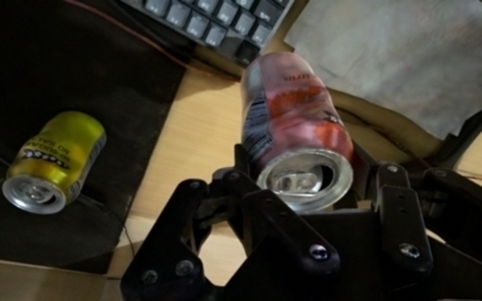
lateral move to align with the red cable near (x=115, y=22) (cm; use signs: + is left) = 15.8
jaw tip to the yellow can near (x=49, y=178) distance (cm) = 23.2
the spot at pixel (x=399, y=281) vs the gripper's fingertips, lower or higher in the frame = lower
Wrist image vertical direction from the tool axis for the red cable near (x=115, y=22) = up
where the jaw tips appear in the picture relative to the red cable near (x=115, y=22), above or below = below
